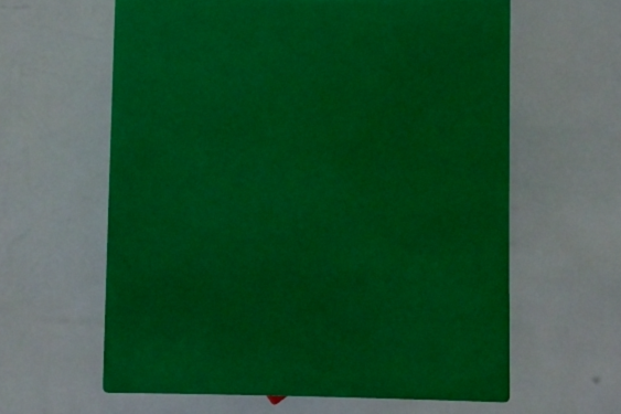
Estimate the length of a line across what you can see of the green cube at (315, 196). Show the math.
Actual span ~ 4.9 cm
Edges: (108, 195), (509, 198)
Span in pixels = sqrt((509 - 108)**2 + (198 - 195)**2) = 401 px
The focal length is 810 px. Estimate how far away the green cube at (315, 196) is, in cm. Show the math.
Depth = focal length * actual span / span in pixels = 810 * 4.9 / 401 = 9.9 cm
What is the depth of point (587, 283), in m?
0.243
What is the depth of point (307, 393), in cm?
9.8
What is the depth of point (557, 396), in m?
0.241
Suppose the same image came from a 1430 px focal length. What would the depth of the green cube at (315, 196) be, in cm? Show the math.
Depth = focal length * actual span / span in pixels = 1430 * 4.9 / 401 = 17.5 cm
